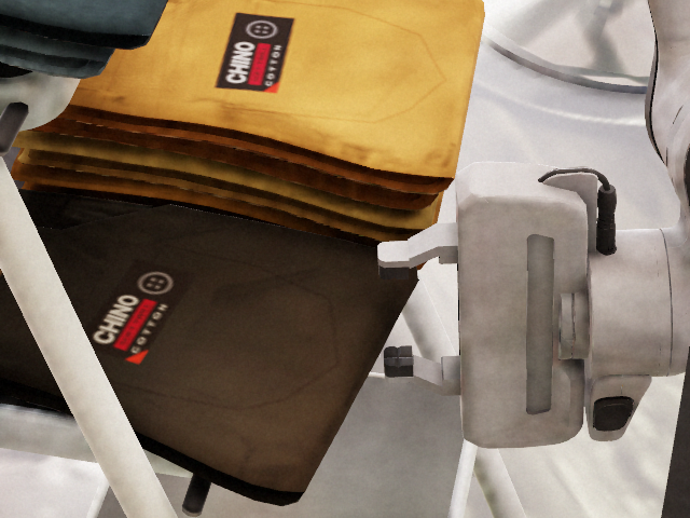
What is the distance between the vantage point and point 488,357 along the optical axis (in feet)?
4.325

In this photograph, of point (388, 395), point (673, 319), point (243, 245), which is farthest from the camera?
point (388, 395)

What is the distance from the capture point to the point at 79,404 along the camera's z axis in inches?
46.96

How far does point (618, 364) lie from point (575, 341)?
0.093 feet

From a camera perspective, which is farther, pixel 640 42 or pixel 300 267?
pixel 640 42

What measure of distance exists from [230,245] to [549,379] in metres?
0.211

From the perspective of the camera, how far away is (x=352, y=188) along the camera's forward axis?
1355 millimetres

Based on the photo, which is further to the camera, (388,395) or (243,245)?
(388,395)

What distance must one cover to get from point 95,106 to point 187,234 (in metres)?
0.096

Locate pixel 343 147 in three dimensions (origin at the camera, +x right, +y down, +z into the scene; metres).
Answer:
(-0.001, -0.067, 1.324)

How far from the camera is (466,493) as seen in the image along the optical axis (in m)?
1.634

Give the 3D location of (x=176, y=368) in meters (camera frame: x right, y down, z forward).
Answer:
(-0.097, 0.063, 1.271)

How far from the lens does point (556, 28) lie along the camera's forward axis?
2447 mm

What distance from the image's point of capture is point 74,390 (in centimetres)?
118.7

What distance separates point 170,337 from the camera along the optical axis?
50.83 inches

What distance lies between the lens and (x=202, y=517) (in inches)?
63.00

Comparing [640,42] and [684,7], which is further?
[640,42]

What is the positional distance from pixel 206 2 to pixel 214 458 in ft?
1.136

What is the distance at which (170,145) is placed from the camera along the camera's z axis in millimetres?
1379

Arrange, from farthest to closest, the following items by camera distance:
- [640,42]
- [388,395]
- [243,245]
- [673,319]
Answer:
[640,42], [388,395], [243,245], [673,319]

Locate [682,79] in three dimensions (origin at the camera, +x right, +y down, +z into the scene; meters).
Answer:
(0.202, -0.107, 1.320)

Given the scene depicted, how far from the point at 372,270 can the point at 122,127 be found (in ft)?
0.581

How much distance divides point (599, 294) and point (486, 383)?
0.101m
